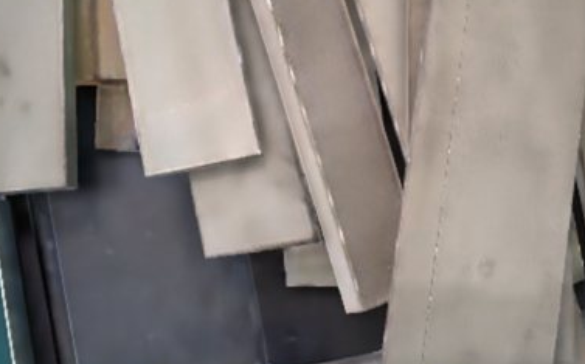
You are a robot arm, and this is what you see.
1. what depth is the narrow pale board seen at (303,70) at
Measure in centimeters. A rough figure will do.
I'd estimate 36 centimeters.
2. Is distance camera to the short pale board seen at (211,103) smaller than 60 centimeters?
yep
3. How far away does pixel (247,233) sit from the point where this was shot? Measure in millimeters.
The camera is 362 millimeters from pixel (247,233).
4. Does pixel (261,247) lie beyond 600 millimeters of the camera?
nope
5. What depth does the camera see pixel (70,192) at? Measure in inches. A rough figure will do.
Around 17 inches.
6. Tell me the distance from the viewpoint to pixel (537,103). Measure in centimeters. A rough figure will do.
It's about 32 centimeters away.
